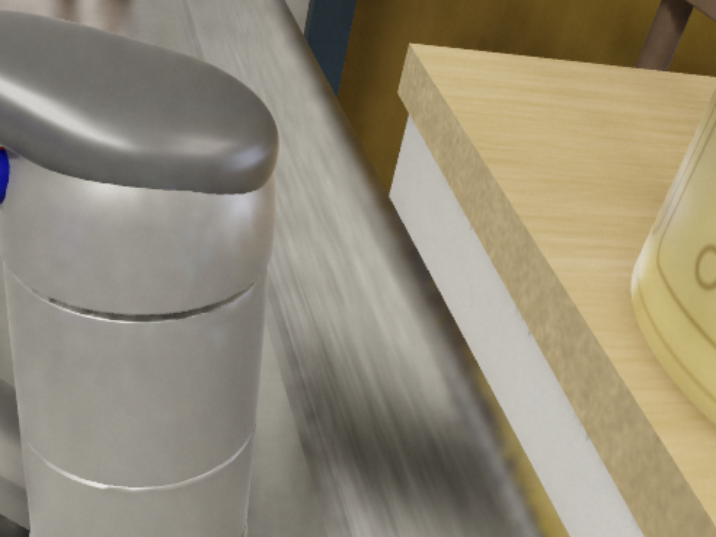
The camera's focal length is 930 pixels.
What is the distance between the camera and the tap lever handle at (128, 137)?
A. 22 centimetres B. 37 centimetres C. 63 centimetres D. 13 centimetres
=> D.
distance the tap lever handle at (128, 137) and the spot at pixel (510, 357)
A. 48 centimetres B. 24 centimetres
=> B.
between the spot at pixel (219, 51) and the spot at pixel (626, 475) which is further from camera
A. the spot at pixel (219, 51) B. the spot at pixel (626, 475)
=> A.
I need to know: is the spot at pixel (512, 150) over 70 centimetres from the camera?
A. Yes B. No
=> B.
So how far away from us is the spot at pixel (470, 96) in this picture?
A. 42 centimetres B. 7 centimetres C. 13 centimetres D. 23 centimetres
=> A.
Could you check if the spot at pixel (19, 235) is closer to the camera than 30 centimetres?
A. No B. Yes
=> B.
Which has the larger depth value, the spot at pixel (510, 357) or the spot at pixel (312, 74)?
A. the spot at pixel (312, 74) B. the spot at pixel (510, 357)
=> B.
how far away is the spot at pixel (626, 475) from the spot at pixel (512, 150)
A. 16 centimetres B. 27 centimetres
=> A.
